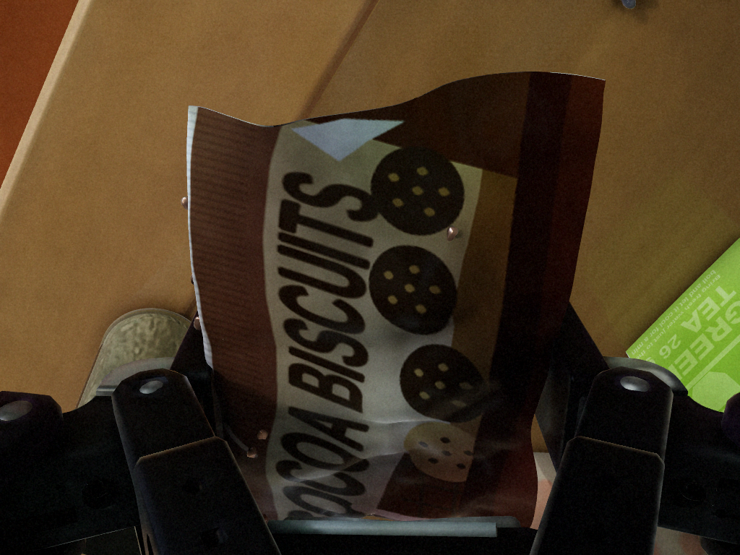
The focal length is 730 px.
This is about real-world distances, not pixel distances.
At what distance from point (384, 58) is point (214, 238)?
0.548ft

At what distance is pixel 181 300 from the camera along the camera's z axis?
30.2 cm

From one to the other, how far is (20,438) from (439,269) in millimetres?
66

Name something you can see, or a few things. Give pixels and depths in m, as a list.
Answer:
- snack bag (438, 337): 0.120 m

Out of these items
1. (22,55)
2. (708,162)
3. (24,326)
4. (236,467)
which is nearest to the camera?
(236,467)

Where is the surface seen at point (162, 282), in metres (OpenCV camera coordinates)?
(-0.085, 0.002, 0.298)

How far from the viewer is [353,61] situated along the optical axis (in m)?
0.259

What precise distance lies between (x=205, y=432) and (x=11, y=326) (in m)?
0.244

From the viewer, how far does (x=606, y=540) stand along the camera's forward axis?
7.7 cm

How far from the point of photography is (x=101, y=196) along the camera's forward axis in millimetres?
282

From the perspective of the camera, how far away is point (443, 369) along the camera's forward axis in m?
0.121

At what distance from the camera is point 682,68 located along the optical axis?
259mm

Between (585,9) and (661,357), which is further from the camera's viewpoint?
(661,357)

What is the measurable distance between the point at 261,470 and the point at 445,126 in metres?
0.067

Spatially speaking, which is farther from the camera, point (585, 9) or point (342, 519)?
point (585, 9)

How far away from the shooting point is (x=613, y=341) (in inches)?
12.20

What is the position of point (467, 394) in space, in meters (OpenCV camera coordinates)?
(0.017, 0.020, 0.127)

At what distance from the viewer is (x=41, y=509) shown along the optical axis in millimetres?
107
